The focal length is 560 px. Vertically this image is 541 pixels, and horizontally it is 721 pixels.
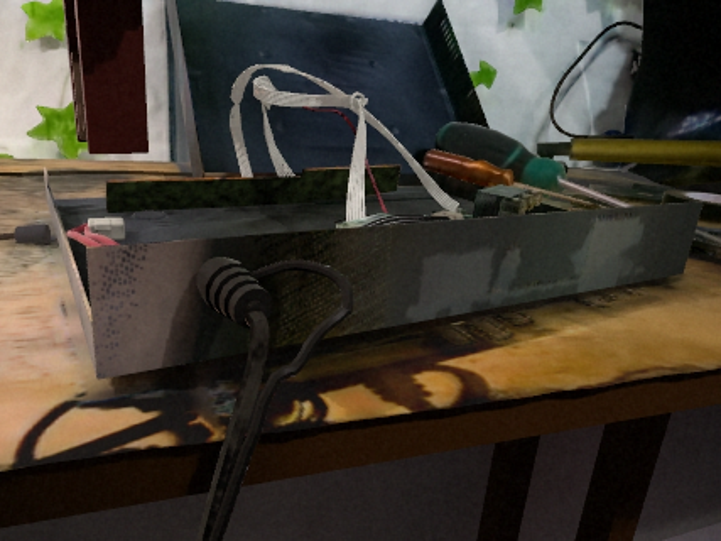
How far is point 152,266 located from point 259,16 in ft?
1.430

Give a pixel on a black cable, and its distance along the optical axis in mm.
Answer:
[36, 230], 257 mm

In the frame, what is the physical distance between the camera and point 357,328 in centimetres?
19.0

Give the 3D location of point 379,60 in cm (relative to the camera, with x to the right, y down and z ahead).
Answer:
(1.8, -20.3, 54.7)

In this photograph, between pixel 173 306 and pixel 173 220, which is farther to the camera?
pixel 173 220

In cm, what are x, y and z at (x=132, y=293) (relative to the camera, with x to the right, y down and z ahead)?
(-6.0, 0.6, 14.6)

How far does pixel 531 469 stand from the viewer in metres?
0.772

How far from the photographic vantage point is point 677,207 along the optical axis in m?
0.265

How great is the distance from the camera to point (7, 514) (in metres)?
0.128

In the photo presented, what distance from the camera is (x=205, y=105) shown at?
0.449 meters

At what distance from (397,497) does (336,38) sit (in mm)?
620

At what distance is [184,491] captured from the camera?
0.143m

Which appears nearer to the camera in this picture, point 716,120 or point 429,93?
point 429,93

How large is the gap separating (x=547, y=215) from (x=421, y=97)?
1.170 ft

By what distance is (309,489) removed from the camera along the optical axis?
74.8 cm

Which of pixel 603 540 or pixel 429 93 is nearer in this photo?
pixel 429 93

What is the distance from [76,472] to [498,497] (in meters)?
0.750

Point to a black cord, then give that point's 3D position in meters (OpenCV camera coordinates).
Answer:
(215, 283), at (-0.037, 0.003, 0.142)

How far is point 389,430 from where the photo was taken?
16.0 cm
